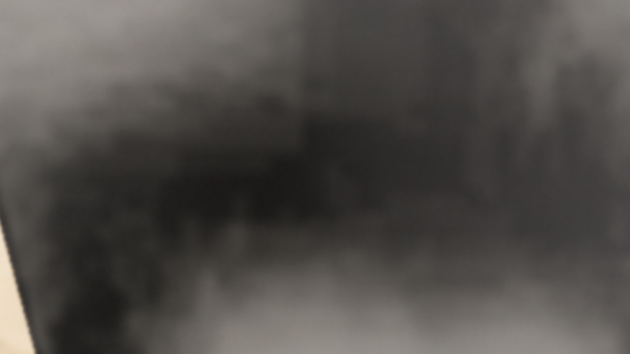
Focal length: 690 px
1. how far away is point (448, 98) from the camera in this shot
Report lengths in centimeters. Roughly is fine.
around 7 cm
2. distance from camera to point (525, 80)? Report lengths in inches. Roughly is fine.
around 3 in
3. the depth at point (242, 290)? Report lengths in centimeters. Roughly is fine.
around 8 cm
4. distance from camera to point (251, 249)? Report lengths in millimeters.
around 80 mm
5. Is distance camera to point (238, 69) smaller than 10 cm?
yes
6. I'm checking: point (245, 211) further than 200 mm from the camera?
no
